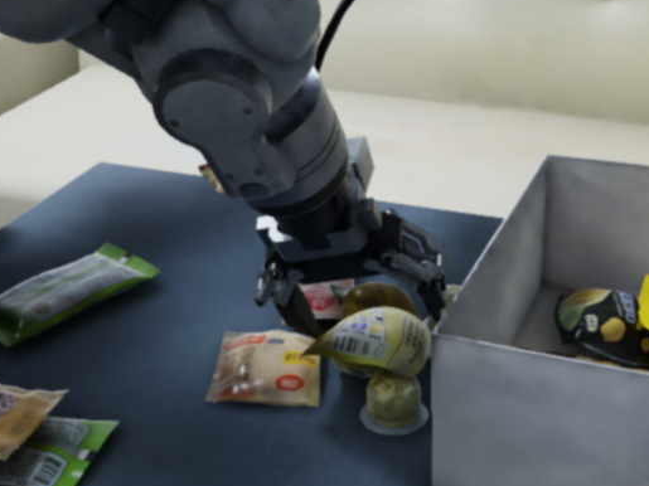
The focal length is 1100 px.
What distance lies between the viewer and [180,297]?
0.947 meters

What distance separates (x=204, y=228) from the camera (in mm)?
1063

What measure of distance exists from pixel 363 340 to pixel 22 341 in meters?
0.295

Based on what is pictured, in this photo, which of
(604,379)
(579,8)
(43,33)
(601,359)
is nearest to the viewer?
(43,33)

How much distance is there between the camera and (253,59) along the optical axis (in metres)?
0.540

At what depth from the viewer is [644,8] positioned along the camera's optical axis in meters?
1.869

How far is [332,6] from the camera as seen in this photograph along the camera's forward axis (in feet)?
6.870

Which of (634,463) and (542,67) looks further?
(542,67)

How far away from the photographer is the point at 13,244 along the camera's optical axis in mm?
1050

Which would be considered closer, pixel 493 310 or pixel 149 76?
pixel 149 76

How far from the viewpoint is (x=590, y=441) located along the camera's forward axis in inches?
25.02

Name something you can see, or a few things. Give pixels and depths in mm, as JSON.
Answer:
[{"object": "jelly cup", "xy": [403, 413], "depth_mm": 759}, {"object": "green snack pack", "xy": [27, 300], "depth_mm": 910}, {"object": "pale yellow chips bag", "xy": [353, 349], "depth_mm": 773}, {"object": "black chips bag", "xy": [591, 311], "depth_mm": 812}, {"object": "beige cracker pack", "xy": [289, 383], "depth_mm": 804}]

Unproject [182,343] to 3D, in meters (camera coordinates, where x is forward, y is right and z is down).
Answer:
(0.882, -0.113, 0.080)

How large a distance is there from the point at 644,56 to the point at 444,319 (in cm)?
137.1

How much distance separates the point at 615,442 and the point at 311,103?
26.1 cm

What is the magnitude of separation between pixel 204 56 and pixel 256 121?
0.041 m

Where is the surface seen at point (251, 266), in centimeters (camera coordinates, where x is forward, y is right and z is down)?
(99.1, -6.5, 2.1)

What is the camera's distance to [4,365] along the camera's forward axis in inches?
34.08
